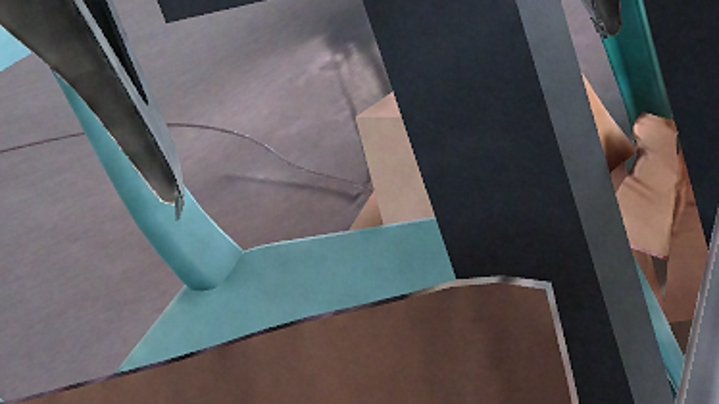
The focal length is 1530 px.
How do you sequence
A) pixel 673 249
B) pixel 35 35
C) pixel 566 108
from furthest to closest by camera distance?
pixel 673 249, pixel 566 108, pixel 35 35

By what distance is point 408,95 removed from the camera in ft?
1.69

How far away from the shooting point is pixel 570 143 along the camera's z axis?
0.52m

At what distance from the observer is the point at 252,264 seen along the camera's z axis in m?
1.14

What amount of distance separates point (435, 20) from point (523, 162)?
57 millimetres

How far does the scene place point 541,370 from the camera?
1.483 feet

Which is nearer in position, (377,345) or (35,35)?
(35,35)

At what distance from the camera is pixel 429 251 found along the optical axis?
107.0 cm

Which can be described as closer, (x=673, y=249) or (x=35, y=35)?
(x=35, y=35)

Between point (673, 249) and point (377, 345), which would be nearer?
point (377, 345)

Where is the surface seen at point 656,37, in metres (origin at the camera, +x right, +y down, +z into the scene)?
(0.176, -0.098, 0.902)

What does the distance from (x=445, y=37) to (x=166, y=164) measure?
0.21 metres

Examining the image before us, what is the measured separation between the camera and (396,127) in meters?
1.42

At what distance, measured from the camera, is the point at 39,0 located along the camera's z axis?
0.28 m

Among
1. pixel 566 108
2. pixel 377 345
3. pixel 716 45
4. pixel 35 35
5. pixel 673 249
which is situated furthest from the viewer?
pixel 673 249

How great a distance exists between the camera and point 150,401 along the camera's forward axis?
526mm

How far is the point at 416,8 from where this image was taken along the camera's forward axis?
1.642ft

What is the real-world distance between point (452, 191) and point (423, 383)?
78 mm

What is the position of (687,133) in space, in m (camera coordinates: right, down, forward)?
(0.200, -0.042, 0.924)

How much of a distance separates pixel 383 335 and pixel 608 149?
1.00m

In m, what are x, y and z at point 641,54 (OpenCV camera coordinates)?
(0.362, -0.189, 1.954)

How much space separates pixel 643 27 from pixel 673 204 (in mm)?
623
